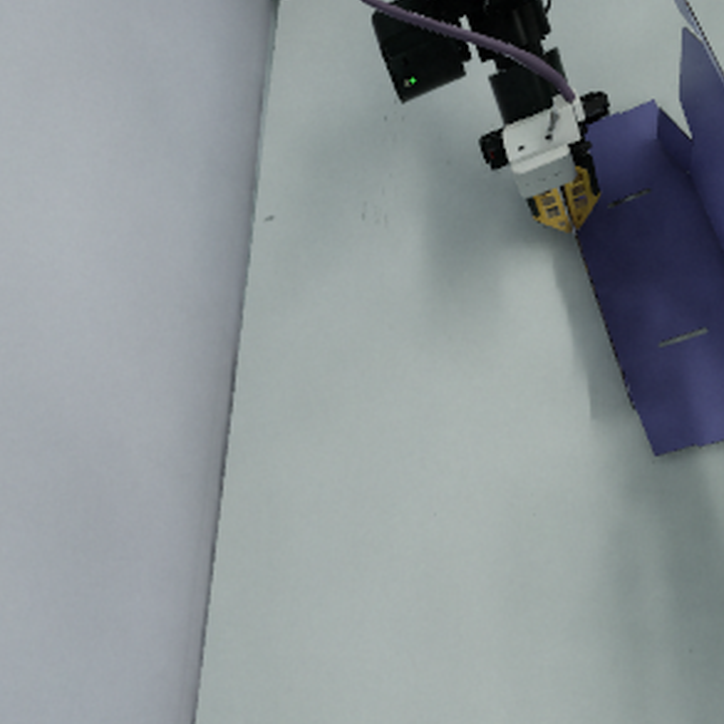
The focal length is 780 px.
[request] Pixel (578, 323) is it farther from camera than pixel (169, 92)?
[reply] No.
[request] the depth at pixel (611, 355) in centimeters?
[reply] Around 63.8 centimeters.
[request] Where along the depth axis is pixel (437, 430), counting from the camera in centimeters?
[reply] Around 67.9 centimeters.
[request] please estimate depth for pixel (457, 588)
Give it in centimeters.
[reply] Around 61.3 centimeters.
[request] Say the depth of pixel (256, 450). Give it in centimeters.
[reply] Around 75.6 centimeters.
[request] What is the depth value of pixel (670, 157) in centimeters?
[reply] Around 68.6 centimeters.
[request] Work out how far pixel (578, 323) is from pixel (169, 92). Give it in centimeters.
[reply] Around 48.2 centimeters.
